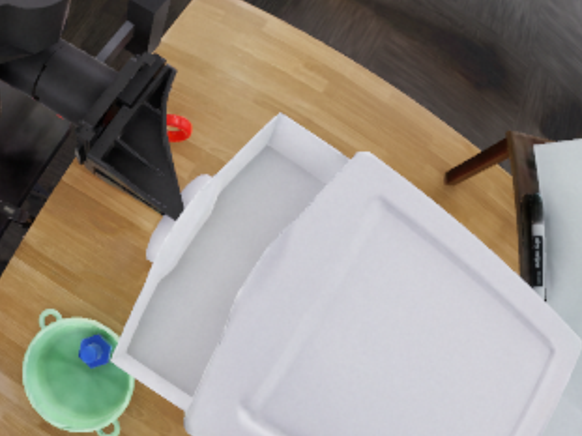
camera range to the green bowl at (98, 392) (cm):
56.6
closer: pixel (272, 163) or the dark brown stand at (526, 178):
pixel (272, 163)
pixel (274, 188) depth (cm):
45.0
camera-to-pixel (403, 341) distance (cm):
36.4
